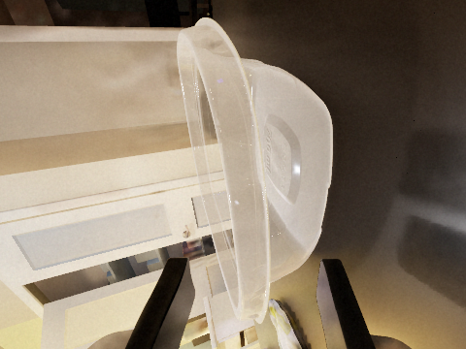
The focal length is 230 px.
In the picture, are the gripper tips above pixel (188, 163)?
no
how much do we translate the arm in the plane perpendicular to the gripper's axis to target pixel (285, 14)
right by 1.6 cm; up by 10.1 cm
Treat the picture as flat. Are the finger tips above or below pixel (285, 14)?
below
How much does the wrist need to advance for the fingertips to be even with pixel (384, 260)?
0.6 cm
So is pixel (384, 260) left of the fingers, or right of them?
right
